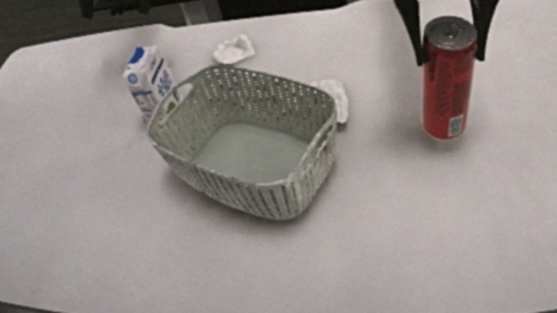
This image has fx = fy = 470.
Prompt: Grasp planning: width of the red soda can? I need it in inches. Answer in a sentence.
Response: That'd be about 2.1 inches.

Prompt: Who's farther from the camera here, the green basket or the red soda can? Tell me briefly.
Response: The green basket, by depth.

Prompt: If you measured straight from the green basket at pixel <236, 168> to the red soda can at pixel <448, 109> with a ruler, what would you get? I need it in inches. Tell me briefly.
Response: About 10.8 inches.

